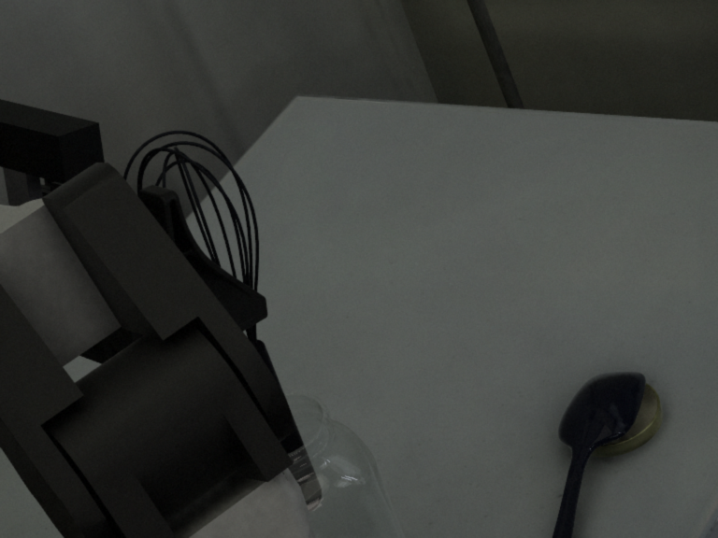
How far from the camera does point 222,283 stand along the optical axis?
112.3 cm

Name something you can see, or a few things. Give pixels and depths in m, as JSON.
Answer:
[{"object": "dark blue spoon", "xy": [589, 427], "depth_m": 1.335}, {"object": "whisk", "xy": [210, 176], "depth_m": 1.105}]

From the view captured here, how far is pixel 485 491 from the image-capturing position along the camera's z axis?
1366mm

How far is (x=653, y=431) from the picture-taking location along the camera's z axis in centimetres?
135.1

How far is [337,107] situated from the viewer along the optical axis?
1818 mm

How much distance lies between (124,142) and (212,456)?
4.107 ft

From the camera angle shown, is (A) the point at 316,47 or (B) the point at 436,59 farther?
(B) the point at 436,59

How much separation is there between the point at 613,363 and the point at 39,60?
69.8 cm

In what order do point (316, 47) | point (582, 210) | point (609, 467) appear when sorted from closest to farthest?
point (609, 467)
point (582, 210)
point (316, 47)

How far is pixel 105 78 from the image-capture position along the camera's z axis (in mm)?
1944

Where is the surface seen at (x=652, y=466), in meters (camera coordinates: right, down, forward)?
(0.190, 0.128, 1.332)

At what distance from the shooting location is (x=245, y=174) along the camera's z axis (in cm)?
178.2

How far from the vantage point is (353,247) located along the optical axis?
1639 mm

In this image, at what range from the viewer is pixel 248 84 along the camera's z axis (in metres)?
2.108

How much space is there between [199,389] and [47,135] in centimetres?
30.7

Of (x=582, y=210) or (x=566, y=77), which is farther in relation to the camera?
(x=566, y=77)

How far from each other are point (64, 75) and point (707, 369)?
76.3 centimetres

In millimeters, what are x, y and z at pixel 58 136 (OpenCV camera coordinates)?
(-147, -65, 1008)
